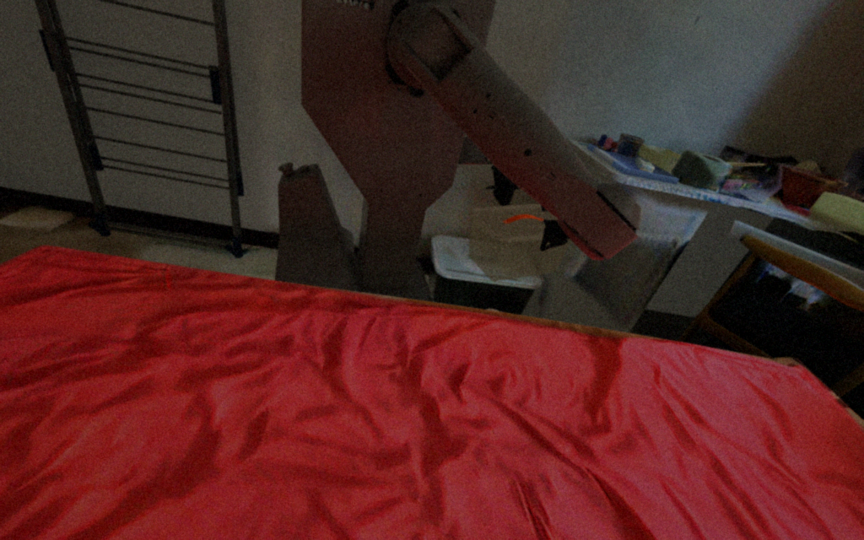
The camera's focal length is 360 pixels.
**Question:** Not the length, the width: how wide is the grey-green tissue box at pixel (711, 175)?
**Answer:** Approx. 0.171 m

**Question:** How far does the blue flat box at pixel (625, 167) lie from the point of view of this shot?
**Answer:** Approx. 1.136 m

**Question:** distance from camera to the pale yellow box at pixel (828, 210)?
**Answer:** Approx. 1.083 m

